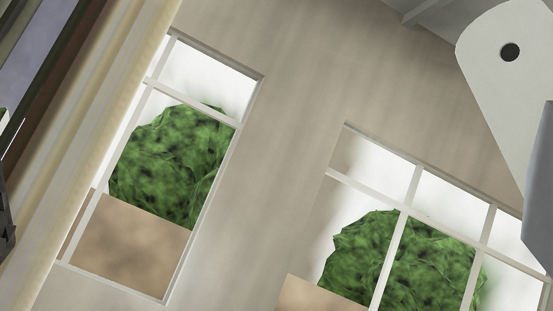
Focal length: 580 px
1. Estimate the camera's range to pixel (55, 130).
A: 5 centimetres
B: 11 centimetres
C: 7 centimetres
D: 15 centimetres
D
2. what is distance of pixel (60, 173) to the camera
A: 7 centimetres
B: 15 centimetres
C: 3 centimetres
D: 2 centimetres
B
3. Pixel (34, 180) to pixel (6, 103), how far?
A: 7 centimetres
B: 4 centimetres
A
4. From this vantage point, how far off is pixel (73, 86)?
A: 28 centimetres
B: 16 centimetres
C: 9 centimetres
B
